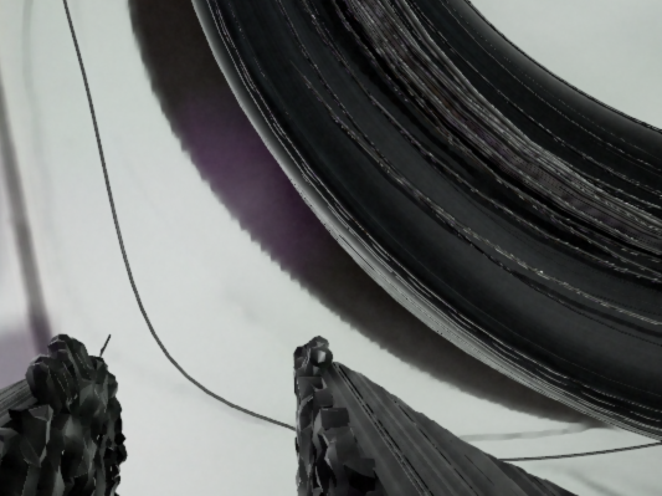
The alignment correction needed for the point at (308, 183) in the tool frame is 0.016m to the right and 0.021m down.
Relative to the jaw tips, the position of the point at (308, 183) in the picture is higher.
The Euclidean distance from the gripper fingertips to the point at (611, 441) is 0.217m.
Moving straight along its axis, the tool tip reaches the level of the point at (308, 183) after 0.127m.
